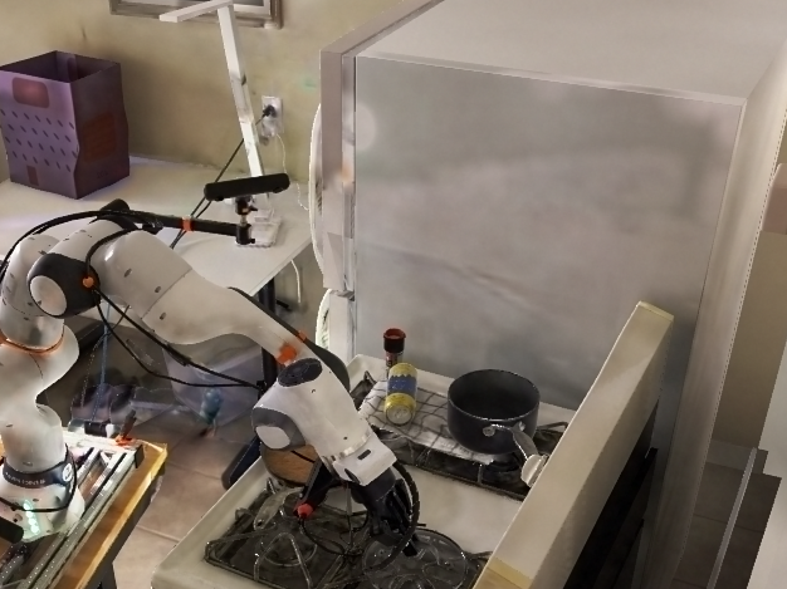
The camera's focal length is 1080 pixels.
I want to know how far the desk lamp at [244, 112] is from the grate at [269, 487]. Roughly is fine.
Answer: 1.3 metres or so.
Please compare the desk lamp at [244, 112] and the dark saucepan at [473, 406] and say which is nearer to the camera.
Answer: I'd say the dark saucepan.
Could you tell me whether the dark saucepan at [473, 406] would fit into a gap 0.2 metres wide?
Answer: yep
How do the grate at [269, 487] and the refrigerator at [338, 261] compare, which is closer to the camera?
Answer: That would be the grate.
